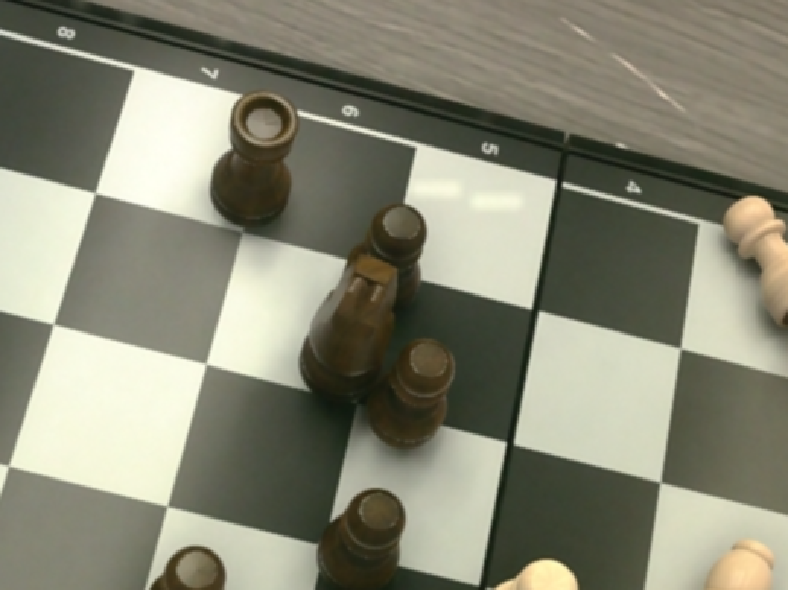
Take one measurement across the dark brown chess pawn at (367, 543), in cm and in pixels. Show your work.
Actual size ≈ 1.5 cm
Endpoints: (328, 523), (399, 559)
Size in the image = √((399 − 328)² + (559 − 523)²) = 80 px
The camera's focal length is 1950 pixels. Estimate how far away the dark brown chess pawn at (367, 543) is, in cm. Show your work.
Depth = focal length × actual size ÷ size in the image = 1950 × 1.5 ÷ 80 = 36.6 cm
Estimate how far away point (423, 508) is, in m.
0.388
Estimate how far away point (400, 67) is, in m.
0.452
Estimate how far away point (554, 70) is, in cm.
45.9
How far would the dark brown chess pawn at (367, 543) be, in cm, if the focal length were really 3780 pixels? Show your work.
Depth = focal length × actual size ÷ size in the image = 3780 × 1.5 ÷ 80 = 70.9 cm
